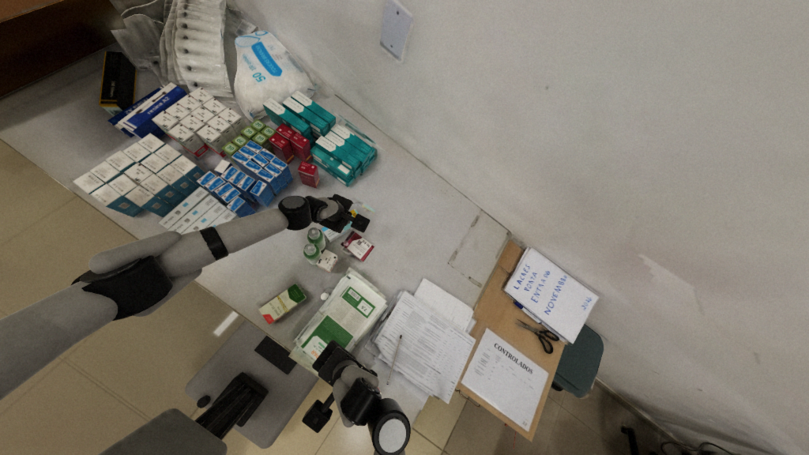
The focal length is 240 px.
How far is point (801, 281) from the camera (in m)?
0.550
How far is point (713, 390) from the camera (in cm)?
106.1
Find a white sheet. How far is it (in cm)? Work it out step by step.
Location: (495, 374)
Endpoints: (474, 355), (538, 402)
Span in the image = √((538 − 474)² + (402 − 355)²) = 79 px
Real span ≈ 29.7 cm
Distance = focal length × real span / span in the image = 240 × 29.7 / 79 = 90.2 cm
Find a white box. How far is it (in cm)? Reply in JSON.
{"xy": [126, 185], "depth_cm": 64.7}
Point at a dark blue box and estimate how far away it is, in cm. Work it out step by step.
Location: (144, 121)
Endpoints: (128, 131), (183, 90)
Span in the image = √((183 − 128)² + (131 − 90)²) = 69 px
Real span ≈ 19.4 cm
Distance = focal length × real span / span in the image = 240 × 19.4 / 69 = 67.5 cm
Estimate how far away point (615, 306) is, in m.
1.007
